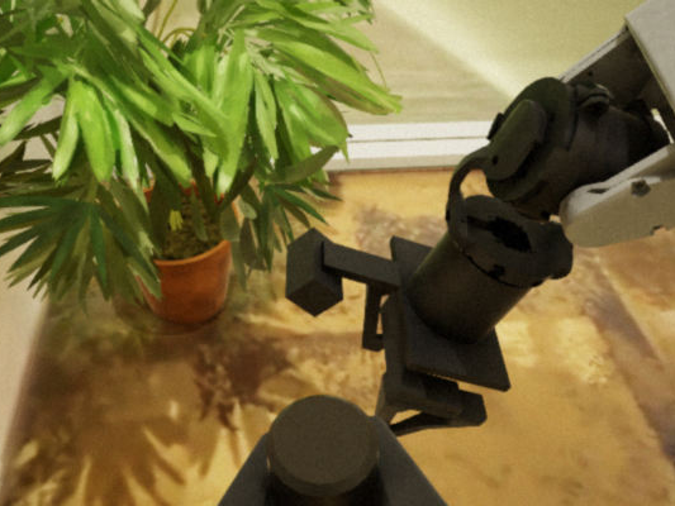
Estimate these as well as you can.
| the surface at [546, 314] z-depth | 115 cm. |
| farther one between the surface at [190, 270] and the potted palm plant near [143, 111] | The surface at [190, 270]. |
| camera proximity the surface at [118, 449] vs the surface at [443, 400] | The surface at [443, 400]. |
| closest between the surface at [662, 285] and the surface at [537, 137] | The surface at [537, 137]. |
